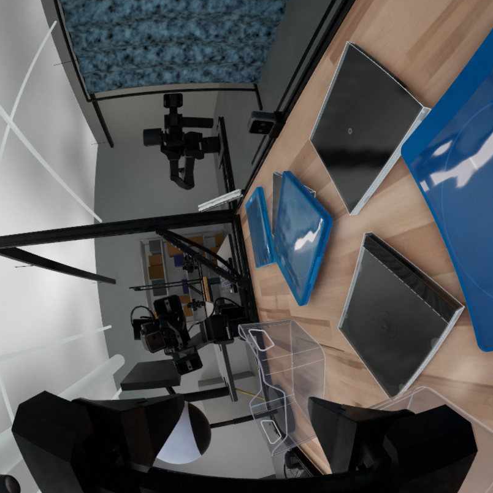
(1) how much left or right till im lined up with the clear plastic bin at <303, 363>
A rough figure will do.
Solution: 0.07 m right.
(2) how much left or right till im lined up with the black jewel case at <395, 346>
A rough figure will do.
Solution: 0.14 m right.
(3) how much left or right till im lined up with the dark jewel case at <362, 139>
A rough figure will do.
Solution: 0.11 m right.
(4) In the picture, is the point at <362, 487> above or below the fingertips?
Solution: Below.
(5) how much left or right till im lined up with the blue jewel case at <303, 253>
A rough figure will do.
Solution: 0.07 m right.
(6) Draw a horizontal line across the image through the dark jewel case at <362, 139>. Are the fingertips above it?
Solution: No.
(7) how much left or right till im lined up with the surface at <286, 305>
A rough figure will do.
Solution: 0.06 m right.
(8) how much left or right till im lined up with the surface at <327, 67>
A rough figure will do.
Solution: 0.09 m right.
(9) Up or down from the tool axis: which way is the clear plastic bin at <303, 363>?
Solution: Down.
